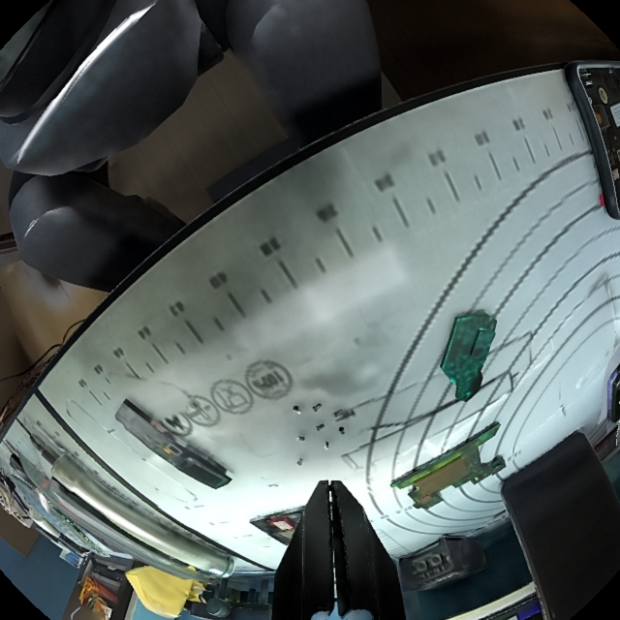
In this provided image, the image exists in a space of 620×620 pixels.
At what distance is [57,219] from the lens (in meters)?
0.130

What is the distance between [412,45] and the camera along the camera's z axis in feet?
1.318

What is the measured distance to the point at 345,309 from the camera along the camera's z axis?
90 mm

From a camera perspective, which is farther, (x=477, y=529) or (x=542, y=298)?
(x=477, y=529)

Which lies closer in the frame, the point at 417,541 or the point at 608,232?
the point at 608,232

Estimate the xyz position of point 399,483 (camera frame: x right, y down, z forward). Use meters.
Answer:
(0.048, 0.092, 0.123)

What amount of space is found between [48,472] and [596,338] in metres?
0.450

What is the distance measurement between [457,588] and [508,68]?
70.2cm

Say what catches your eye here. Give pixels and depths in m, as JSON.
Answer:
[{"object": "long metallic cylinder", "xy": [96, 493], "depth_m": 0.130}, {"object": "dark electronic module", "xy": [127, 416], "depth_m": 0.106}, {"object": "green motherboard", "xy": [429, 481], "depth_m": 0.121}, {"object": "green circuit board", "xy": [471, 359], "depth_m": 0.093}]

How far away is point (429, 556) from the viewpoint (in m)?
0.159

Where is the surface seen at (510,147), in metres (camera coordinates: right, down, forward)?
(0.069, -0.056, 0.067)

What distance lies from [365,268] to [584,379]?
0.518 ft

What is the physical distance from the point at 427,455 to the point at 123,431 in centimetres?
15.9

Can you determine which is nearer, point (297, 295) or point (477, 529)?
point (297, 295)

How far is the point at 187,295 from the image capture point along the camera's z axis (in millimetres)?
88

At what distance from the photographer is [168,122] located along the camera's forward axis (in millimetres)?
662

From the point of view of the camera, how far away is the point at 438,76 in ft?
1.372

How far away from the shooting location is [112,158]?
2.270ft
